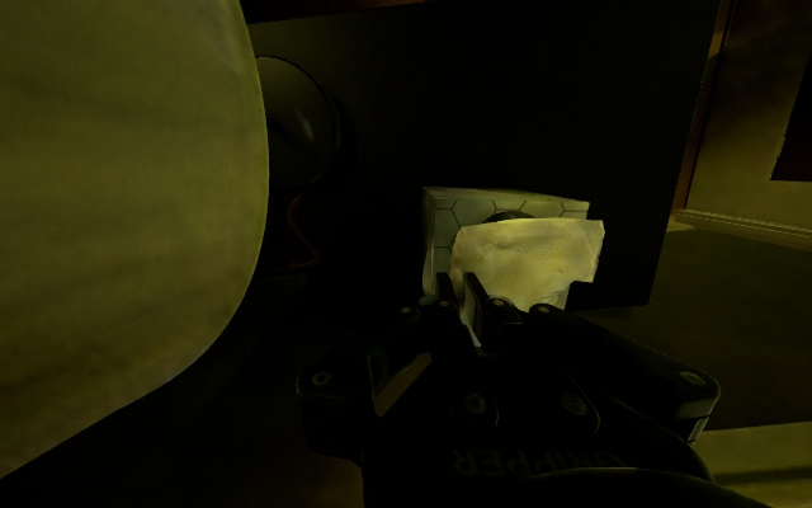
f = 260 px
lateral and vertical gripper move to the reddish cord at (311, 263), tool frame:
left by 6.0 in, then down by 1.7 in
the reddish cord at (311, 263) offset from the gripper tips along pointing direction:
5.9 in
